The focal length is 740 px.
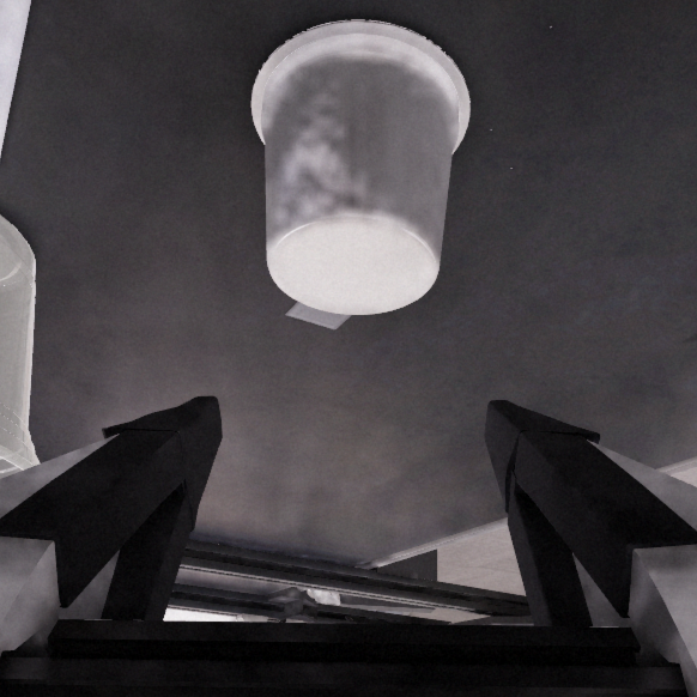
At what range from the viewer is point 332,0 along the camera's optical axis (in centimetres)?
14.9

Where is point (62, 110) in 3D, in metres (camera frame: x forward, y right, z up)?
(0.177, -0.067, 0.056)

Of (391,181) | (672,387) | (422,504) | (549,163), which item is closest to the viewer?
(391,181)

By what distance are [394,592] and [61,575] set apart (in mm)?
537

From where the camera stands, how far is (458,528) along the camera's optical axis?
47.8cm

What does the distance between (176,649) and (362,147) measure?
9.5 centimetres

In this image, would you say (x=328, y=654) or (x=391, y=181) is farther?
(x=391, y=181)

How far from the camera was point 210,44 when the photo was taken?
0.521ft

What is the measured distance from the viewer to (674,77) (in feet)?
0.528

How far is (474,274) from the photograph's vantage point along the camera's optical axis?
22.7 centimetres

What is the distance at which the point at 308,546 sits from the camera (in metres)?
0.539

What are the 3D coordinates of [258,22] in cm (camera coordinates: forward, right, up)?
(15.4, -1.8, 6.6)

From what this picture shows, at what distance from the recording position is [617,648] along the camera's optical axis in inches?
3.52

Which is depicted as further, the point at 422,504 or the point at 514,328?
the point at 422,504

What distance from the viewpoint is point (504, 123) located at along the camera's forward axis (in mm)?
174

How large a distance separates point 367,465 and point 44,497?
0.286 metres

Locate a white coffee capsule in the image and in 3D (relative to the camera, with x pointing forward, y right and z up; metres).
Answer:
(339, 234), at (0.142, -0.002, 0.022)

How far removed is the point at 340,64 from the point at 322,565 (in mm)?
479
